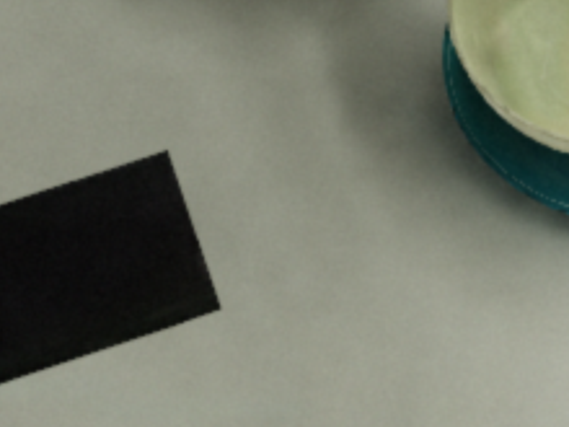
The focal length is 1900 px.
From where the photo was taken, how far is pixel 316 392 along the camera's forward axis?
50.5 centimetres

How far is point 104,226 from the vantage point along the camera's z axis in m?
0.527

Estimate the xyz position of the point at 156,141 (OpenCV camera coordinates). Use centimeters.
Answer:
(-3.6, -2.0, 53.6)

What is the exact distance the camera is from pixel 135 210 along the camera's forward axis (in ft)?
1.732

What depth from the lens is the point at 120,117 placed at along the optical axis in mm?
540

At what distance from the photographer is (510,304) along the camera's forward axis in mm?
512

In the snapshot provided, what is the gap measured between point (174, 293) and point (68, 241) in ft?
0.108

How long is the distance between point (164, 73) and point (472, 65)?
0.318ft

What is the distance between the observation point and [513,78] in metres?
0.514

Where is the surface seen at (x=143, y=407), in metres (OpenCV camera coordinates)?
(-0.037, 0.051, 0.506)

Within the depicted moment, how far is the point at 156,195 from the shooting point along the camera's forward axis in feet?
1.737

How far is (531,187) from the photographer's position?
51.2 centimetres
